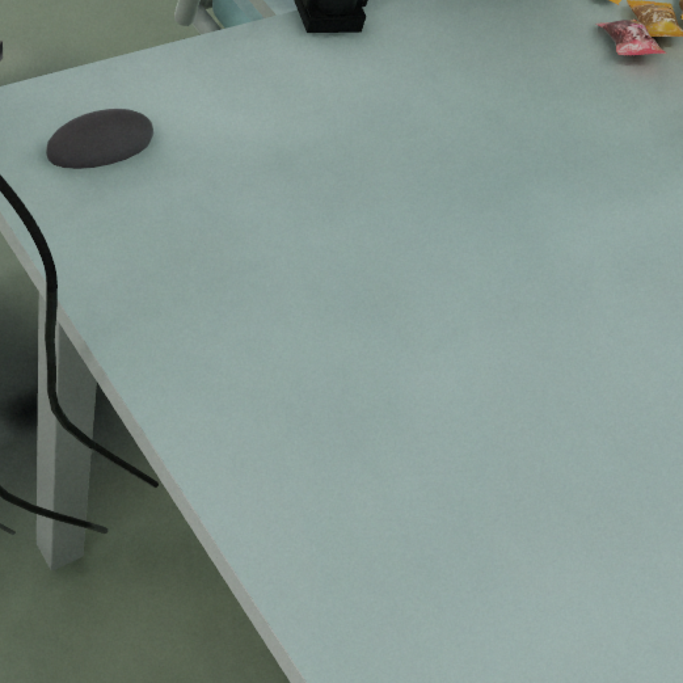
The distance from the camera to the dark grey computer mouse at <117, 130> is 97.8cm.
The surface at <523, 4> and the surface at <513, 299> differ in depth, and the closer of them is the surface at <513, 299>.
Measured in 3D, the distance from the surface at <351, 355> to the dark grey computer mouse at <117, 130> is 29.2cm.
The camera is separated from the surface at <353, 192> by 103.6cm.
